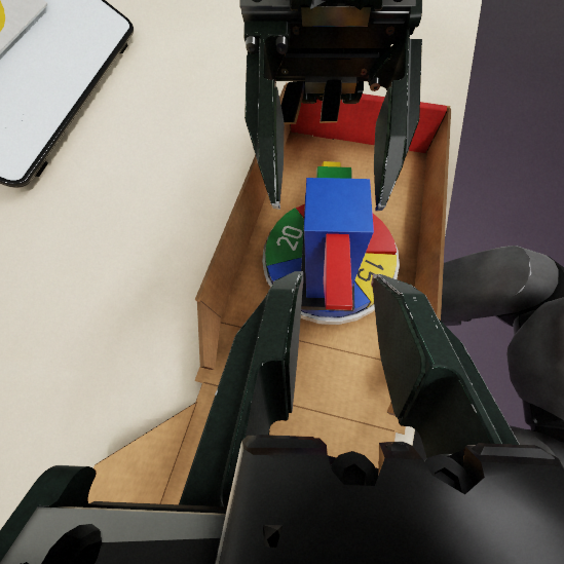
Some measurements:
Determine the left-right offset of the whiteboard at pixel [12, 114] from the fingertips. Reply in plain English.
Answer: Just about 31.5 cm left.
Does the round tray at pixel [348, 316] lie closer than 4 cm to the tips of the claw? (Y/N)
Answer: N.
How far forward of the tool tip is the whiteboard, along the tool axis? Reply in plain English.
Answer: The whiteboard: 21.7 cm.
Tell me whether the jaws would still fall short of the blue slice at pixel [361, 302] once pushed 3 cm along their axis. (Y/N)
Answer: Y.
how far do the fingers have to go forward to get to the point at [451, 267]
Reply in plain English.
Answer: Estimated 25.2 cm.
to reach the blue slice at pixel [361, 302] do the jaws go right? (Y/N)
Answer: Y.
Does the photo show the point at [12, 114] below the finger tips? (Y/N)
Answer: N.
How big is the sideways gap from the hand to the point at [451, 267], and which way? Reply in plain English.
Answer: Something like 19.9 cm right.
